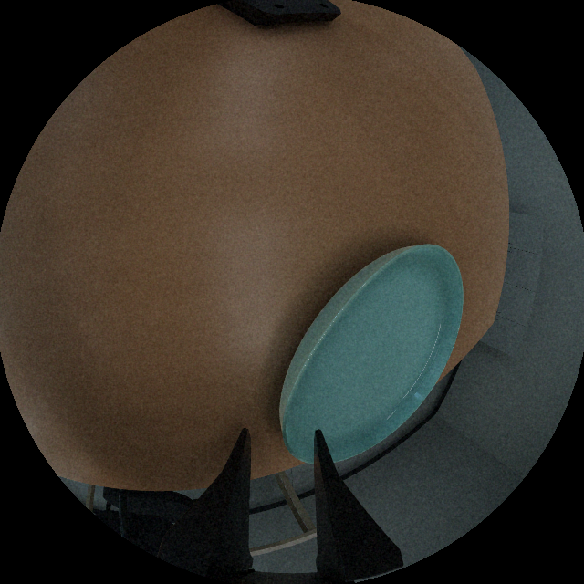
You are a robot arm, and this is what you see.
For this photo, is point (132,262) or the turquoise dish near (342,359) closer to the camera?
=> Point (132,262).
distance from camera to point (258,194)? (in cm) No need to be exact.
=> 8 cm.
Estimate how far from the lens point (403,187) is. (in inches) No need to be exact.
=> 4 in.
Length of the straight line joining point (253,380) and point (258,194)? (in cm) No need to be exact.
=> 9 cm.
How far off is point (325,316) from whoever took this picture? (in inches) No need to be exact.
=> 3 in.
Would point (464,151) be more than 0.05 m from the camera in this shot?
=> Yes.
